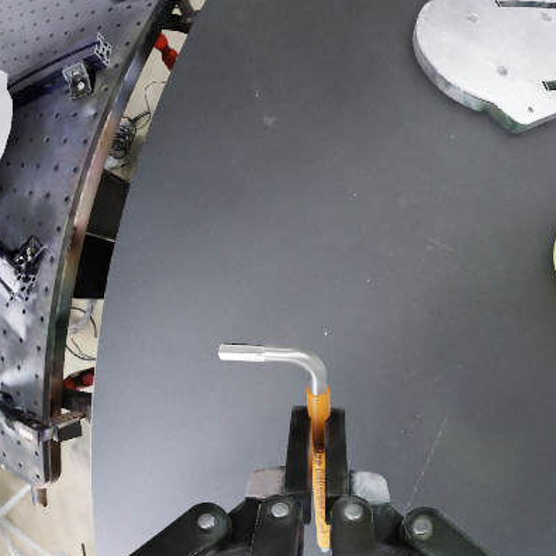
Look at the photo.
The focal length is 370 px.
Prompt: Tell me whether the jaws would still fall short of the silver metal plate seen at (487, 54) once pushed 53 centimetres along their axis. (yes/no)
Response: no

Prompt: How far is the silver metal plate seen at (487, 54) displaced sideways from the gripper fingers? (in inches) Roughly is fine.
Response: right by 6 inches

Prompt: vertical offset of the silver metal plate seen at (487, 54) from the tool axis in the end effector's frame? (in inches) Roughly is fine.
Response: up by 7 inches

